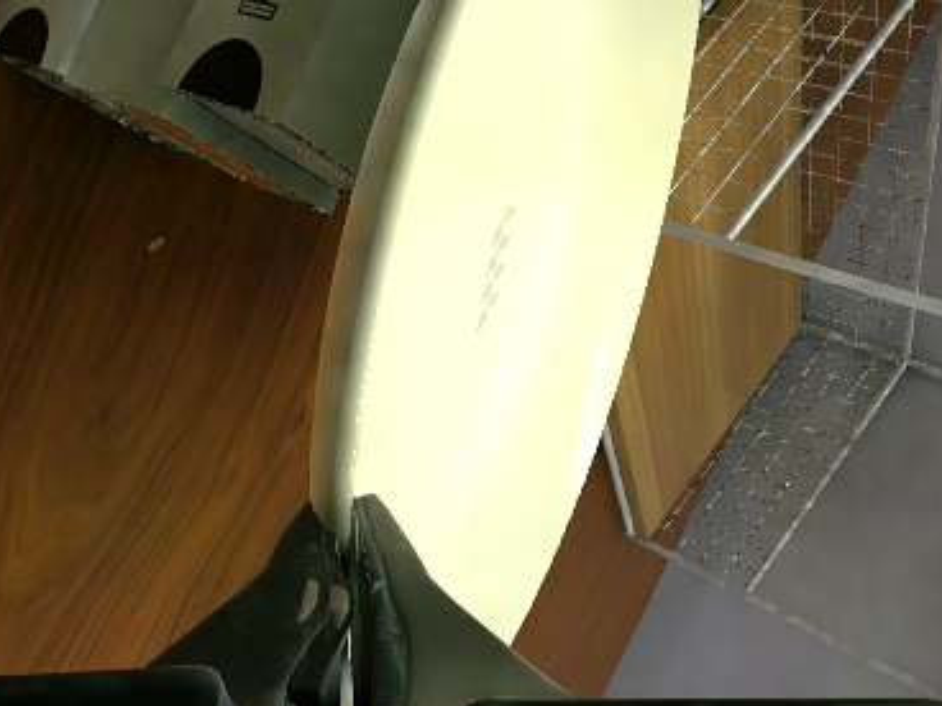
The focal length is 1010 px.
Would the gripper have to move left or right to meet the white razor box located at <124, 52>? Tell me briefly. For the white razor box located at <124, 52>, it's left.
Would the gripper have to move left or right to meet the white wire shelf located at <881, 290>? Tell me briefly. For the white wire shelf located at <881, 290>, it's right.
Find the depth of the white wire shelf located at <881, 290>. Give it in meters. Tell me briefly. Roughly 0.334 metres.
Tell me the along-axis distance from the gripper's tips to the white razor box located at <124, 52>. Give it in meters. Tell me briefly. Around 0.099 metres forward.
